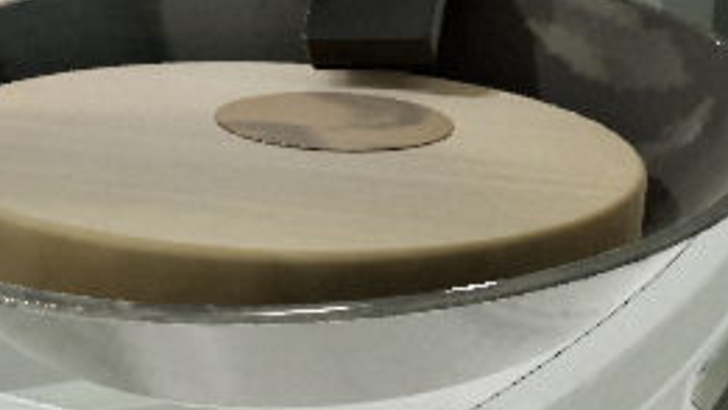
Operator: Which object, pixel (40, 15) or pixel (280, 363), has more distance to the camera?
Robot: pixel (40, 15)
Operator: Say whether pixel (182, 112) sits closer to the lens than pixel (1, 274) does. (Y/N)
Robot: N
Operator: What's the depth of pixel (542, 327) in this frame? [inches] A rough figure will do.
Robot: 6
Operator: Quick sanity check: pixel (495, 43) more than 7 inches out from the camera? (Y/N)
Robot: Y
